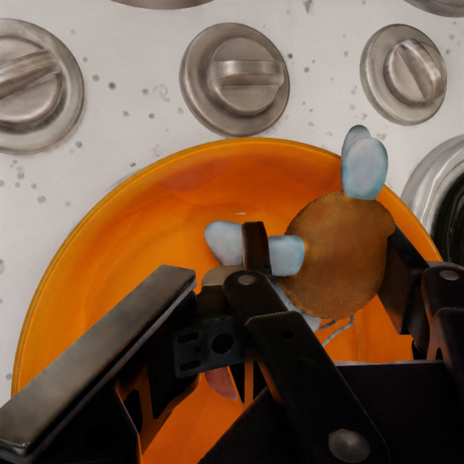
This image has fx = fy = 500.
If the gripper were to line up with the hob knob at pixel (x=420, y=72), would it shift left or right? right
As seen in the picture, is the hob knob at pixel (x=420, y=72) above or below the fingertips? above
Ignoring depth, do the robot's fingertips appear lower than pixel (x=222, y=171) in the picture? yes
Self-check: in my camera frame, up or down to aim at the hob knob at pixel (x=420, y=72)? up
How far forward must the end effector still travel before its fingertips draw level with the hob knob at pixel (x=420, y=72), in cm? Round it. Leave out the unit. 11
